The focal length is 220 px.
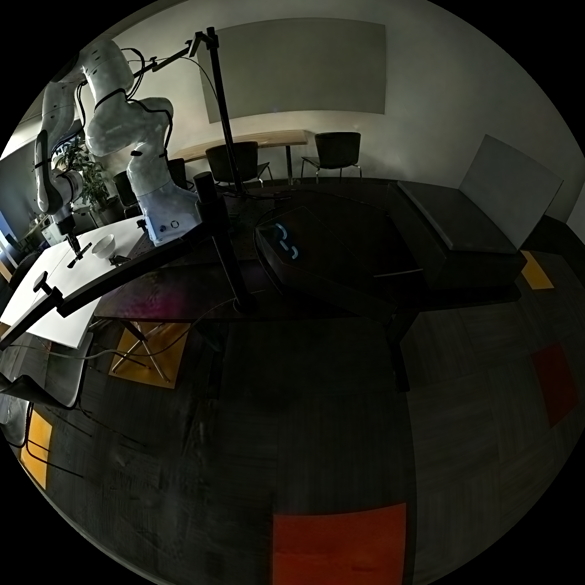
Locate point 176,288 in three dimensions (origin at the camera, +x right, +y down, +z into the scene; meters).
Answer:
(-0.276, -0.010, 0.477)

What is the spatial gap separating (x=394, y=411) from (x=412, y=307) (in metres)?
0.819

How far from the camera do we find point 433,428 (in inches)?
32.29

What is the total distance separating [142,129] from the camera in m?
0.330

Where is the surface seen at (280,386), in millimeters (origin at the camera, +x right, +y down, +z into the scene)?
(-62, 484, 1068)

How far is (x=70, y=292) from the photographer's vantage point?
0.602 m

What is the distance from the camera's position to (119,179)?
5.689 feet

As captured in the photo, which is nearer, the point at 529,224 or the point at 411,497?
the point at 529,224

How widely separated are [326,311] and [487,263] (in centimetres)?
37.7

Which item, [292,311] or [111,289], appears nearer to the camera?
[111,289]

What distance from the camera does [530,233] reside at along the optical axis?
288 millimetres

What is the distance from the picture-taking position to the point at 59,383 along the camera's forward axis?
62.4 cm

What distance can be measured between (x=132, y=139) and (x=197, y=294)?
1.347 ft

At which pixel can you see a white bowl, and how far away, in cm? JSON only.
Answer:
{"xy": [104, 251], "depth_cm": 65.8}

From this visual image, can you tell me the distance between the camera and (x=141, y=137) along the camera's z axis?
35.5cm

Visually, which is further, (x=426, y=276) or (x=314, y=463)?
(x=314, y=463)

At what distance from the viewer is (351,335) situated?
1.229m

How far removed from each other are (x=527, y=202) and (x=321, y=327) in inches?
45.39

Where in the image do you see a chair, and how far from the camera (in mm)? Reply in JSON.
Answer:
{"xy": [330, 147], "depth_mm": 1600}

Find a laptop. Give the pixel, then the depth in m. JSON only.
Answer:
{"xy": [477, 217], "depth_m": 0.413}
